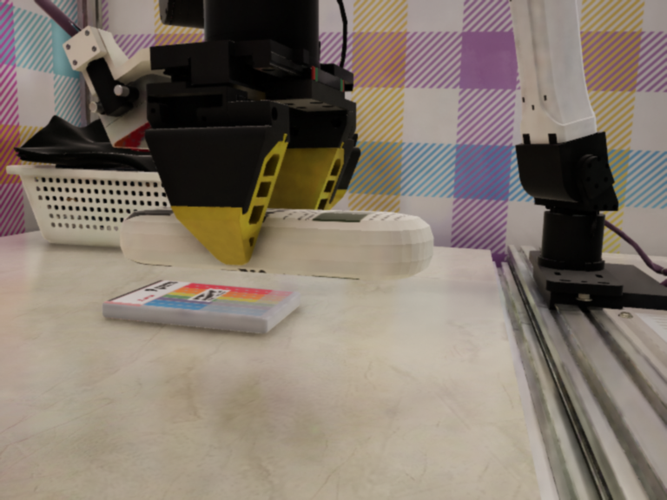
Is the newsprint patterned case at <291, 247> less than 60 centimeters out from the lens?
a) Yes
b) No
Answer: a
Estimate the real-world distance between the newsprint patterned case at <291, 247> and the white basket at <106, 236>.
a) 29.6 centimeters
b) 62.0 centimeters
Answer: b
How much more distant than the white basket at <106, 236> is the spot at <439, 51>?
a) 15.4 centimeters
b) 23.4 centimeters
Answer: a
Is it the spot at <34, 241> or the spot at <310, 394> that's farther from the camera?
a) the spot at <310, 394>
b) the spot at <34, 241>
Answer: b
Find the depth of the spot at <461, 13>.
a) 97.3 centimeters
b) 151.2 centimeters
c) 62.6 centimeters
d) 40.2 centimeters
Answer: a
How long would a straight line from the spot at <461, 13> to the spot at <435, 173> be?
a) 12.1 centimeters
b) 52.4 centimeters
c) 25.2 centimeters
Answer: c
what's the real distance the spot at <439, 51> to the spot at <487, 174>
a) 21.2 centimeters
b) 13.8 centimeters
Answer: a
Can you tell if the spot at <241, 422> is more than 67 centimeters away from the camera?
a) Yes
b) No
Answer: b
